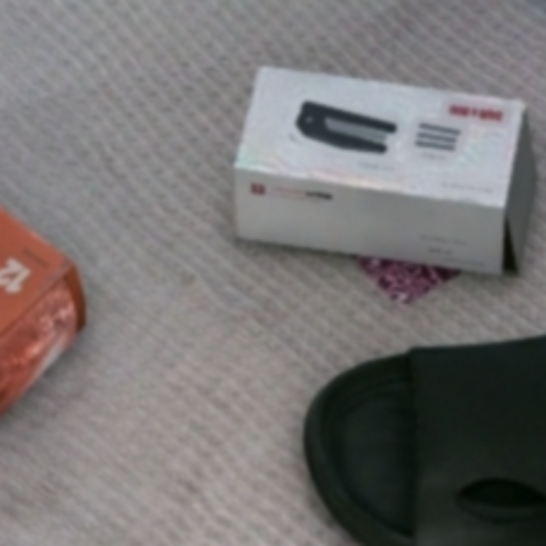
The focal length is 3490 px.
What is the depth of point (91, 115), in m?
1.702
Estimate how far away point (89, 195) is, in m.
1.674
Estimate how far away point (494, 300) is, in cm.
163.7
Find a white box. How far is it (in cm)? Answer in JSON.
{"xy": [452, 169], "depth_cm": 160.7}
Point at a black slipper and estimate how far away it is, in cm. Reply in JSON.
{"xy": [418, 452], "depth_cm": 154.6}
